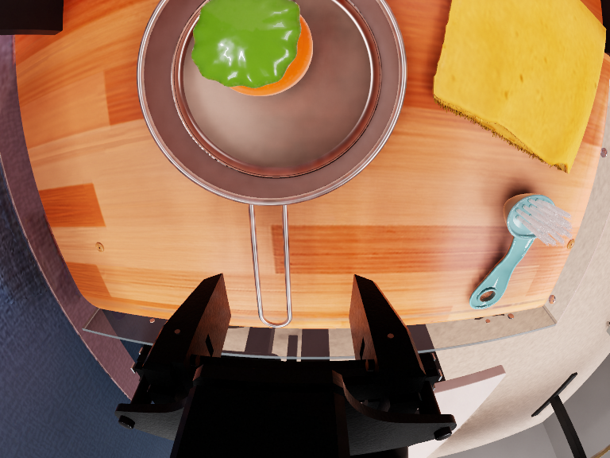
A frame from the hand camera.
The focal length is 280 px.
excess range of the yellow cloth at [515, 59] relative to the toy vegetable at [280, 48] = 3 cm
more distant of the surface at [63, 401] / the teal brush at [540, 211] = The surface at [63, 401]
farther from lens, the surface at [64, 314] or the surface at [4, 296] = The surface at [64, 314]
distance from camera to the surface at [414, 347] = 8 cm
